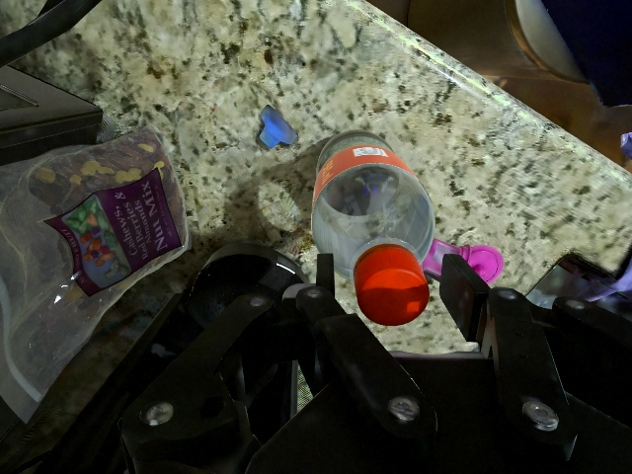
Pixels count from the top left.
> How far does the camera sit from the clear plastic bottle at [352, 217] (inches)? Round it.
About 7 in
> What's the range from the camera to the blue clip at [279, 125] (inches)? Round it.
About 13 in
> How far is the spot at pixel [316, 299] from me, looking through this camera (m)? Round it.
About 0.12 m
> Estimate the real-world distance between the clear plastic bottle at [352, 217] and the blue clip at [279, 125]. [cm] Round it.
About 18 cm
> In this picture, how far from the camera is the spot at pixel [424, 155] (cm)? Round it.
About 34 cm
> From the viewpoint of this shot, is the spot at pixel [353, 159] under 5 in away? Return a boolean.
False
